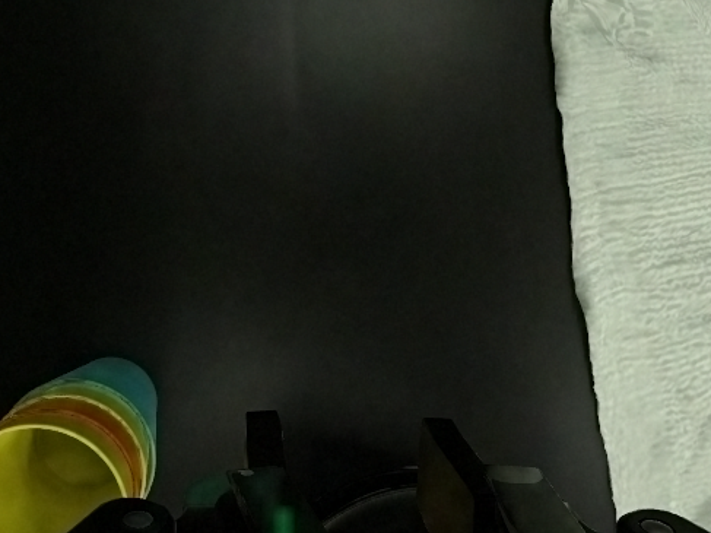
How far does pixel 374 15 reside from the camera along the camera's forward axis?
0.415m

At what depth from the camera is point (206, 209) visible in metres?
0.420

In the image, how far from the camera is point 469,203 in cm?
43.8

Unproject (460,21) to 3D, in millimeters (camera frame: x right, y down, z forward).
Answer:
(60, -145, 421)

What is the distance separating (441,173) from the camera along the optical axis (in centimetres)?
43.4

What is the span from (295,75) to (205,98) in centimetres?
5.6

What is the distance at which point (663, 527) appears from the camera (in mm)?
129

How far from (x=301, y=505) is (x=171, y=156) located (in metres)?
0.333

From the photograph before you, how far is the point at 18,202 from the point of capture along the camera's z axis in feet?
1.329

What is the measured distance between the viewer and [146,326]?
42.6 centimetres

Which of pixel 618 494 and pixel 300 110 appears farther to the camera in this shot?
pixel 618 494

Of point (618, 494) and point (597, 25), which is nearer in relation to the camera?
point (597, 25)

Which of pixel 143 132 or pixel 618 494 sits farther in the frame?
pixel 618 494

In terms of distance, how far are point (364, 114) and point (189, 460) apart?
236 mm

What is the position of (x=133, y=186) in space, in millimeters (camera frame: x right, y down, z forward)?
(-134, -48, 412)

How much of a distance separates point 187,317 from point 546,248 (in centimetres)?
22.0

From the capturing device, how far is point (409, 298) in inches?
17.43
